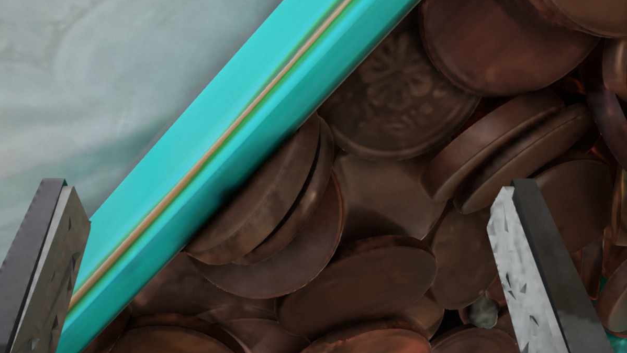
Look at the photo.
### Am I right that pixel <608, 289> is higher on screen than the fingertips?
no

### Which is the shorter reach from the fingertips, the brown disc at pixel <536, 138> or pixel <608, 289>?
brown disc at pixel <536, 138>

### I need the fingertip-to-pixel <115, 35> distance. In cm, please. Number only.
18.3

